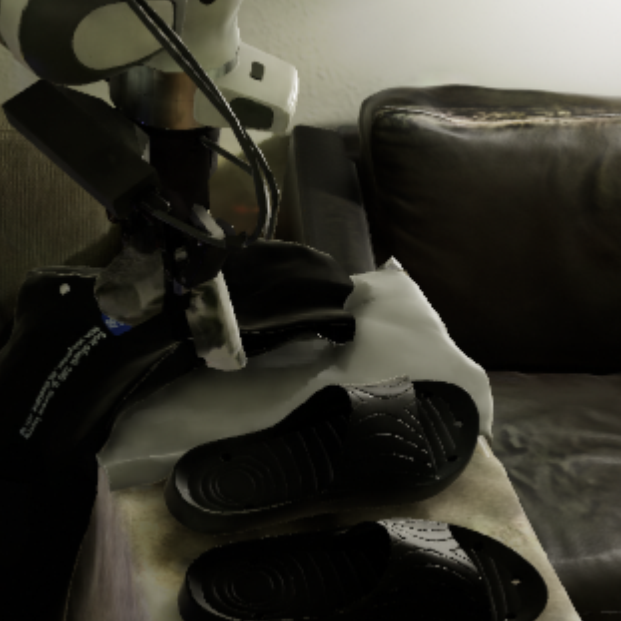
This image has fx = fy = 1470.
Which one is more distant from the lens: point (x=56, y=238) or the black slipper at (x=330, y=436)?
Point (x=56, y=238)
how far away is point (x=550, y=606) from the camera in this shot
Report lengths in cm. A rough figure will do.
125 centimeters
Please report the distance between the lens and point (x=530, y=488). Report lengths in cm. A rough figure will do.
220 centimeters
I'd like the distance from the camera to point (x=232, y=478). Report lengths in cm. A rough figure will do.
129 centimeters
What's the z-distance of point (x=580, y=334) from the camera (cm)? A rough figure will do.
240 centimeters
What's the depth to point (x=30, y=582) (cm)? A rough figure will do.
142 centimeters
